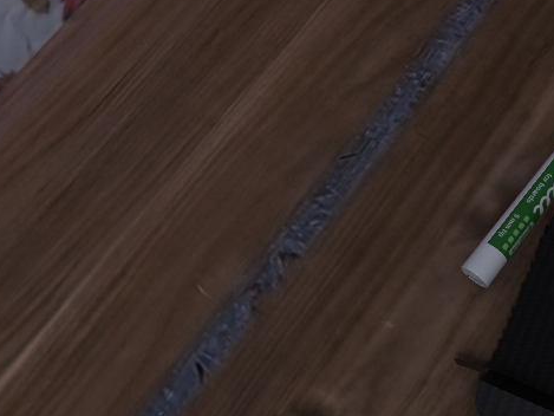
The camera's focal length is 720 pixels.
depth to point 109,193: 504mm.
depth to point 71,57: 566mm.
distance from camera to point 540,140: 418mm.
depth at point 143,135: 515mm.
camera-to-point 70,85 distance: 555mm.
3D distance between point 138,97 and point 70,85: 59mm.
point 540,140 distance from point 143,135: 266mm.
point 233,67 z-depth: 514mm.
